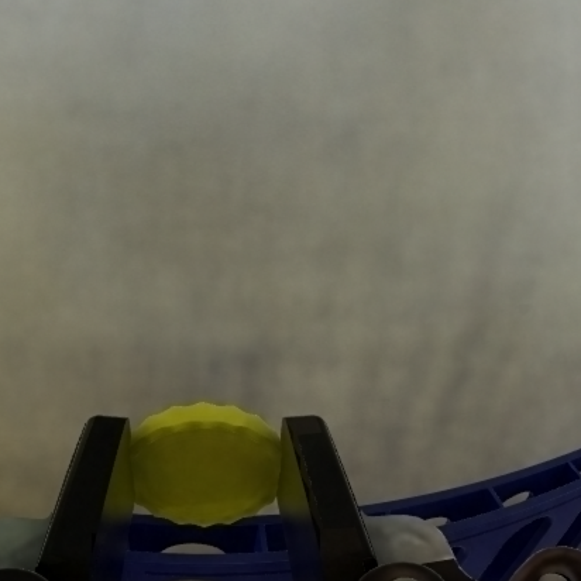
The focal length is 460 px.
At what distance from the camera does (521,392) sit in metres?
0.330

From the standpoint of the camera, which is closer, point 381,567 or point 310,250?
point 381,567

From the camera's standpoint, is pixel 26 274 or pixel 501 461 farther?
pixel 501 461

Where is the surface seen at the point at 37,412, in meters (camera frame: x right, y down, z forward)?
(-0.168, 0.092, 0.275)

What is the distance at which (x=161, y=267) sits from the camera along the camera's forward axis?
24.1 centimetres

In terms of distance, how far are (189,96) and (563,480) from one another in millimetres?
230

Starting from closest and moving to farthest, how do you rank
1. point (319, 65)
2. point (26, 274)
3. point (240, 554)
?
point (240, 554), point (319, 65), point (26, 274)

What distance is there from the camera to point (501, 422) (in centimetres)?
34.1

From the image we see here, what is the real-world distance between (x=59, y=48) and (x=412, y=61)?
0.609 ft

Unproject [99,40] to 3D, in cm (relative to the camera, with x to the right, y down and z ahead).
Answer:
(-9.2, -12.2, 18.5)

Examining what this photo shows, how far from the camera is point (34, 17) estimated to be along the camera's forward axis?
0.567 ft

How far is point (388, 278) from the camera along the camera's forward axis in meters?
0.265

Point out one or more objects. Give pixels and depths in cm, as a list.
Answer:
- yellow disc (172,446): 8.2 cm

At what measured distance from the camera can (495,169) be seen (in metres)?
0.248

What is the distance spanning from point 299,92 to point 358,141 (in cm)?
4.1

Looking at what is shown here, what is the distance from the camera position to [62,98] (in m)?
0.194

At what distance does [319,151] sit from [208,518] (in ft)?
0.606

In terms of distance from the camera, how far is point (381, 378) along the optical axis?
297mm
